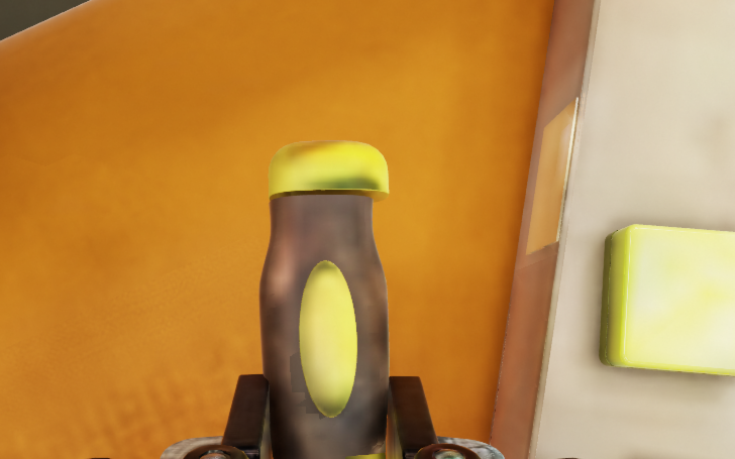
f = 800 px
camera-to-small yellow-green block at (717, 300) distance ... 29 centimetres.
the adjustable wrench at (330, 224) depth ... 17 centimetres.
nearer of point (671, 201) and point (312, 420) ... Point (312, 420).
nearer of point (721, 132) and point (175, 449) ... Point (175, 449).
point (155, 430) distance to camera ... 29 centimetres.
